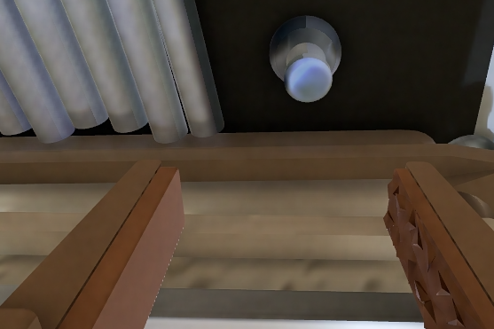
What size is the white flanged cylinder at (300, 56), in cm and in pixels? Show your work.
True span ≈ 3.3 cm
Edge pixels: (269, 46), (336, 68)
Span in the image = √((336 − 269)² + (68 − 46)²) = 71 px
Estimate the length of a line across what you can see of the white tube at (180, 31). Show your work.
True span ≈ 1.7 cm
Edge pixels: (161, 37), (200, 25)
Span in the image = √((200 − 161)² + (37 − 25)²) = 41 px
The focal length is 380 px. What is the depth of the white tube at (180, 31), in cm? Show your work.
Distance = focal length × true span ÷ span in the image = 380 × 1.7 ÷ 41 = 15.8 cm
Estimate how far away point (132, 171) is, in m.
0.062
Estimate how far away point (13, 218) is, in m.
0.117
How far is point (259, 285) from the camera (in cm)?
11.1
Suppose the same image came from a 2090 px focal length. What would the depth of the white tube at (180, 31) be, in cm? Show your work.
Distance = focal length × true span ÷ span in the image = 2090 × 1.7 ÷ 41 = 86.7 cm
